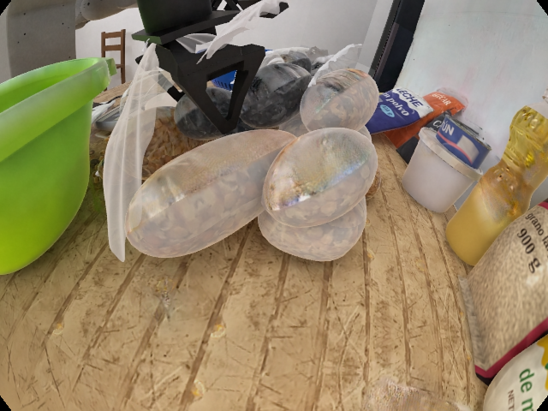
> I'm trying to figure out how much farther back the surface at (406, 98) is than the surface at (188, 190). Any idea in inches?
11.1
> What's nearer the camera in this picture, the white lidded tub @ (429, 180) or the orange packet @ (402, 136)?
white lidded tub
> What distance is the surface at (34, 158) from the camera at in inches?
3.4
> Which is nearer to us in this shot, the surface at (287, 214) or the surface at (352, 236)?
surface at (287, 214)
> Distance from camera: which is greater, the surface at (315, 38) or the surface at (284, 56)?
surface at (315, 38)
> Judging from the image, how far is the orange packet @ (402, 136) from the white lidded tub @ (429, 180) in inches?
7.9
